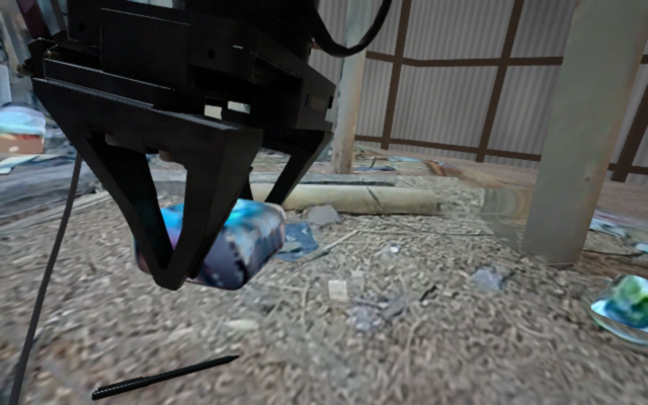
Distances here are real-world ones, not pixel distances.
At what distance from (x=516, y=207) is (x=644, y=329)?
0.515 meters

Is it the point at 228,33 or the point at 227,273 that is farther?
the point at 227,273

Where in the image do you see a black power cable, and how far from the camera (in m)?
(14, 396), 0.253 m

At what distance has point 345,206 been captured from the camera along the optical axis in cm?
81.3

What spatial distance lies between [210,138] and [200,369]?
1.048 ft

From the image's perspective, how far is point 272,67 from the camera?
9.8cm

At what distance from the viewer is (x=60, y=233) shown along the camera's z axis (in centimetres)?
33.9

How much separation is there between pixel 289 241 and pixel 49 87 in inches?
21.43

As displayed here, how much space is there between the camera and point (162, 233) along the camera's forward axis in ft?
0.378

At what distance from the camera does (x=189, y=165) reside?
80 mm

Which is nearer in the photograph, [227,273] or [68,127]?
[68,127]

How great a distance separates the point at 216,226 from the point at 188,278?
0.118 feet

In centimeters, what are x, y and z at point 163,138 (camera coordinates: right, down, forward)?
(-4.5, -1.8, 7.8)

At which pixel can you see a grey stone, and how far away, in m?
(329,223), 0.721 m

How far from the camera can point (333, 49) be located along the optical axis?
0.102 metres

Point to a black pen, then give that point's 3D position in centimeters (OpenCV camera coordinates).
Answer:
(103, 393), at (-20.8, 18.0, 26.4)

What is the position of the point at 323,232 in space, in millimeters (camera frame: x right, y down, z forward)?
(-1, 76, 714)

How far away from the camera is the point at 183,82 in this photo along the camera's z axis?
0.078 m

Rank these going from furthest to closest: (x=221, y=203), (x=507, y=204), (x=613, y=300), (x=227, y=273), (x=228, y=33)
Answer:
(x=507, y=204) → (x=613, y=300) → (x=227, y=273) → (x=221, y=203) → (x=228, y=33)

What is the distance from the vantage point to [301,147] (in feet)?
0.537
